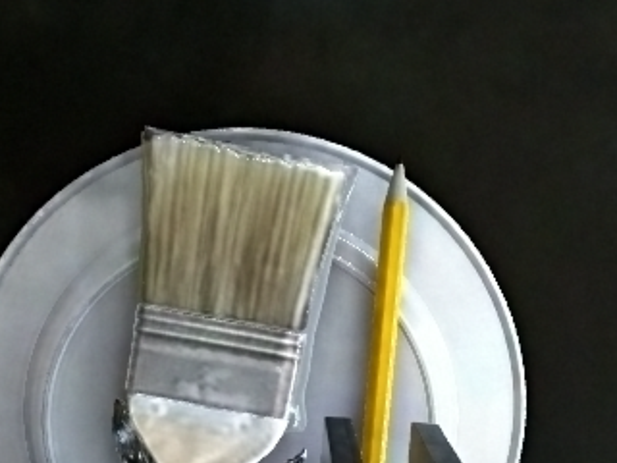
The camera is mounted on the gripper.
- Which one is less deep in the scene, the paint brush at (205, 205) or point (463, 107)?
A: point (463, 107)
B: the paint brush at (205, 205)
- B: the paint brush at (205, 205)
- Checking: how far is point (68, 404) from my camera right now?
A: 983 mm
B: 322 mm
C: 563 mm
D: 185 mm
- D: 185 mm
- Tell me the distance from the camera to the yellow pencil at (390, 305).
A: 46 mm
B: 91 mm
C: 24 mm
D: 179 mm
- D: 179 mm
